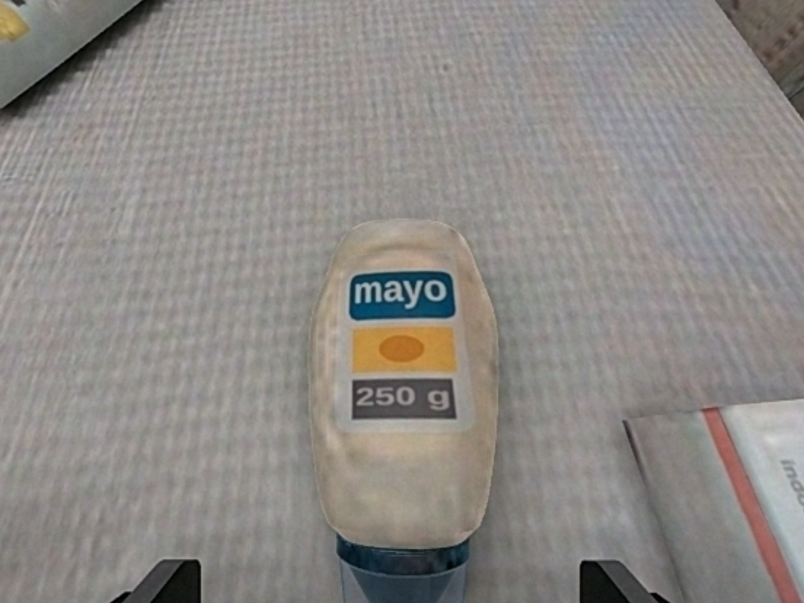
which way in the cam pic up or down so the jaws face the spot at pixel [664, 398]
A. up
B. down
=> A. up
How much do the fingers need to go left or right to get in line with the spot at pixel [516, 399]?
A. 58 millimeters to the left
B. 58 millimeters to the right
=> B. 58 millimeters to the right
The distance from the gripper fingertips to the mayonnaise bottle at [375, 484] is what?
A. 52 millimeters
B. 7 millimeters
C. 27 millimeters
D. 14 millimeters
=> C. 27 millimeters
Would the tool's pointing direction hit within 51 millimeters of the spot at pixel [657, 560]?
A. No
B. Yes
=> A. No
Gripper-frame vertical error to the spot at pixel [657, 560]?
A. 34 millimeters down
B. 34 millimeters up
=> A. 34 millimeters down
